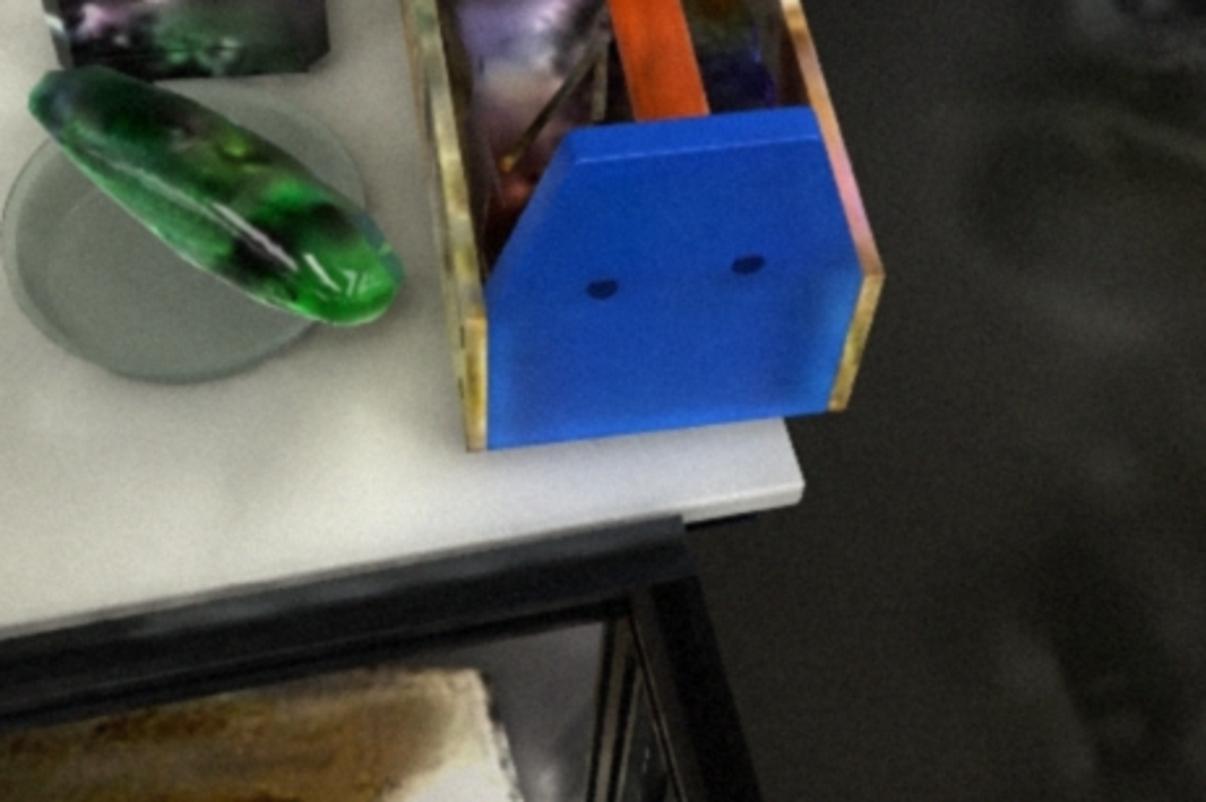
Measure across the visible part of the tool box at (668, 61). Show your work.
True size: about 12.0 cm
Endpoints: (414, 99), (812, 40)
Size in the image = sqrt((812 - 414)^2 + (99 - 40)^2) = 402 px
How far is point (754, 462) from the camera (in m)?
0.562
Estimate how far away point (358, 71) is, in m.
0.647
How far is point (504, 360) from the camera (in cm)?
52.3
